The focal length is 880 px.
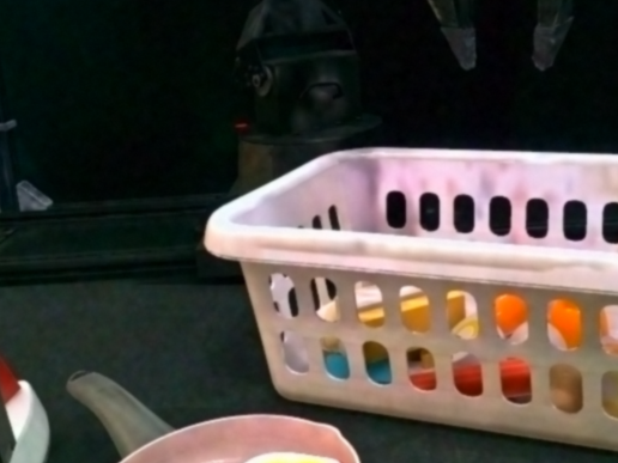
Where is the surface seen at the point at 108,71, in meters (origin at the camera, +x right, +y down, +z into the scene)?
(-0.200, -0.161, 0.893)

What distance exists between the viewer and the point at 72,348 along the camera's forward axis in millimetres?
620

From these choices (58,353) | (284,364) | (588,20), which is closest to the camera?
(284,364)

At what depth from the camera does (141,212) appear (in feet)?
3.001

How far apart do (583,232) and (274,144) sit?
0.873ft

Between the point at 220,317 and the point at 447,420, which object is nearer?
the point at 447,420

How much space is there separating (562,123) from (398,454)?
52.7 centimetres

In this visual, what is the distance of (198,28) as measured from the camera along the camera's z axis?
2.919 ft

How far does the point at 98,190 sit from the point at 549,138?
0.469m

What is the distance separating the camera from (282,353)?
0.493 m

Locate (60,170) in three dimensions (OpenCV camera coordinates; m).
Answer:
(-0.254, -0.064, 0.927)

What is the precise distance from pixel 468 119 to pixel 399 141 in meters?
0.080

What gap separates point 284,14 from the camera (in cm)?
72.1

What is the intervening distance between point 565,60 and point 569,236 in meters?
0.220

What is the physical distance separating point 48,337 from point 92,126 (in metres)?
0.328

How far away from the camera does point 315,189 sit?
1.898ft

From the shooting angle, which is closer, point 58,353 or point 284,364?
point 284,364

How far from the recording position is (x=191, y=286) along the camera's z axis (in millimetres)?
716

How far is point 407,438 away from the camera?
46.6 cm

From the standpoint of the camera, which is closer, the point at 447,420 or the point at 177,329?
the point at 447,420

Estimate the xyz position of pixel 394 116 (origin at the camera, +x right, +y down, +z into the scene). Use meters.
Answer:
(0.091, -0.122, 0.920)

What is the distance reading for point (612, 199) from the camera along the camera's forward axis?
540mm

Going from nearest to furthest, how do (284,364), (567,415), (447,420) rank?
1. (567,415)
2. (447,420)
3. (284,364)
